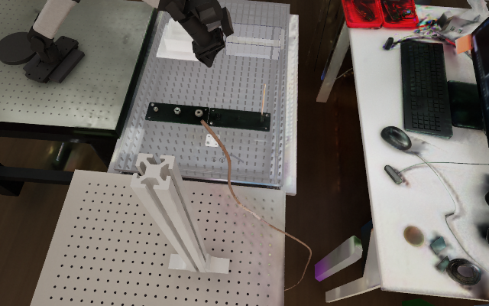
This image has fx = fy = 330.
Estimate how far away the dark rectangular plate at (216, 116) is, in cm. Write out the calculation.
True span ≈ 20.0 cm
Edge pixels: (208, 116), (270, 122)
Span in pixels = √((270 - 208)² + (122 - 116)²) = 62 px
Distance = focal length · true span / span in pixels = 330 · 20.0 / 62 = 106.5 cm
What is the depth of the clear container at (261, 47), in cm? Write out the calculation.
True span ≈ 21.6 cm
Edge pixels: (225, 38), (284, 44)
Span in pixels = √((284 - 225)² + (44 - 38)²) = 59 px
Distance = focal length · true span / span in pixels = 330 · 21.6 / 59 = 120.8 cm
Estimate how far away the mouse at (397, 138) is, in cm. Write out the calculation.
True span ≈ 10.6 cm
Edge pixels: (382, 128), (410, 147)
Span in pixels = √((410 - 382)² + (147 - 128)²) = 34 px
Distance = focal length · true span / span in pixels = 330 · 10.6 / 34 = 102.9 cm
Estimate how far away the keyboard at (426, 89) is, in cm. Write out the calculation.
True span ≈ 16.0 cm
Edge pixels: (402, 91), (447, 89)
Span in pixels = √((447 - 402)² + (91 - 89)²) = 45 px
Distance = focal length · true span / span in pixels = 330 · 16.0 / 45 = 117.3 cm
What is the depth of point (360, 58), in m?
1.279
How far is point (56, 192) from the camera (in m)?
1.717
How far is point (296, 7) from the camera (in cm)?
247.8
